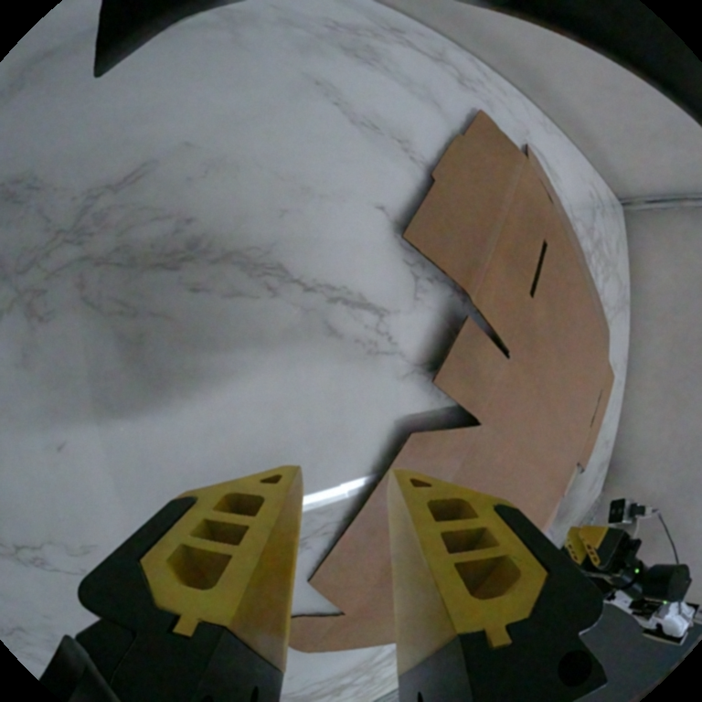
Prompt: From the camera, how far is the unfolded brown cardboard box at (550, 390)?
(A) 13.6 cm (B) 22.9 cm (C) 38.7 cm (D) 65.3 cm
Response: B

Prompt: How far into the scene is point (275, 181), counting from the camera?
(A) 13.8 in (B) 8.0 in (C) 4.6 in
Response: C

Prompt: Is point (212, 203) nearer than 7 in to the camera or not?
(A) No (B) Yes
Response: B

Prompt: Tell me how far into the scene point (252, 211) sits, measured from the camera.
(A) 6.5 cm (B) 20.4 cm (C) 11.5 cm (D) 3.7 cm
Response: C

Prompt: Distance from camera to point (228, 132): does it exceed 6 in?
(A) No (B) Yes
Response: A

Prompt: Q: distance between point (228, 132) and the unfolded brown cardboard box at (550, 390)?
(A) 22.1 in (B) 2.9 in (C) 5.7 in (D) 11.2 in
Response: D

